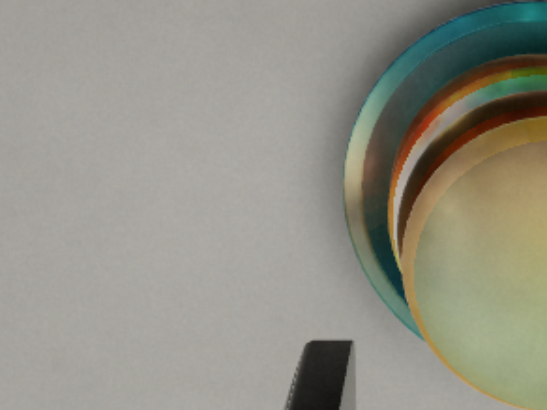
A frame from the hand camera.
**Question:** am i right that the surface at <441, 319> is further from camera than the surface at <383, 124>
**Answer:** no

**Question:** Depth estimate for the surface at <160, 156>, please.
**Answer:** 29.1 centimeters

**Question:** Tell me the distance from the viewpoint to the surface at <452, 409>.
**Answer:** 29.9 centimeters

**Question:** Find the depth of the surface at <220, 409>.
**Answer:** 30.9 centimeters

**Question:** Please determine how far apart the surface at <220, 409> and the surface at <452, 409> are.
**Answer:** 6.3 centimeters

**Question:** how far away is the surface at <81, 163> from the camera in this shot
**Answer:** 29.5 centimeters

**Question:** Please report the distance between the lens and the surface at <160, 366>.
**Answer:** 30.8 centimeters

